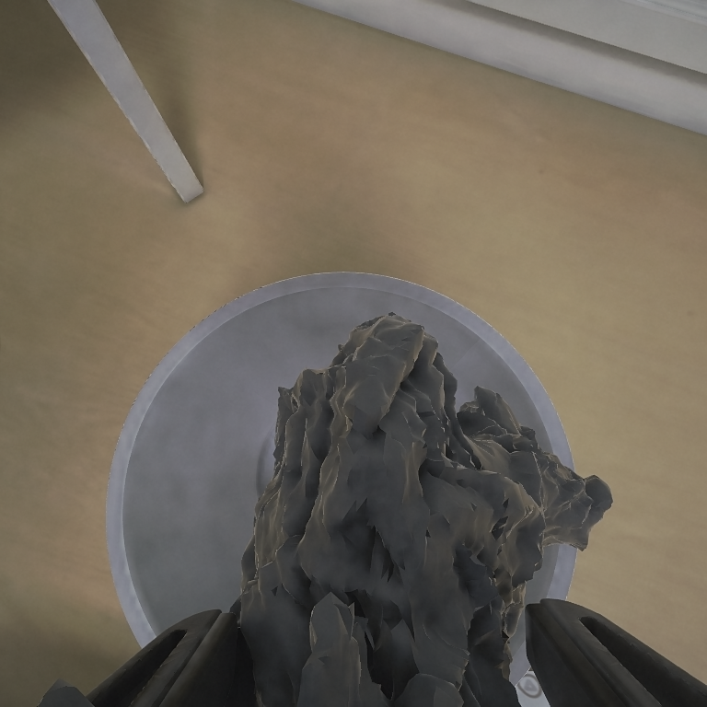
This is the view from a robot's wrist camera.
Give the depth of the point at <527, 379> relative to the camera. It's 0.248 m away.
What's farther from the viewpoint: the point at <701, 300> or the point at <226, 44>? It would be the point at <226, 44>.
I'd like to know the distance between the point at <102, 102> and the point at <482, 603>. Close to 0.675 m.
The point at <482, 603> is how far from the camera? Estimated at 0.071 m.
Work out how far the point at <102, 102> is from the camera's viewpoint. 0.575 m.
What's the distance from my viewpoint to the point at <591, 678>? 0.063 m or so.
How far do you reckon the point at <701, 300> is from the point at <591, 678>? About 0.554 m, straight-line.
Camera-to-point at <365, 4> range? Close to 0.563 m.
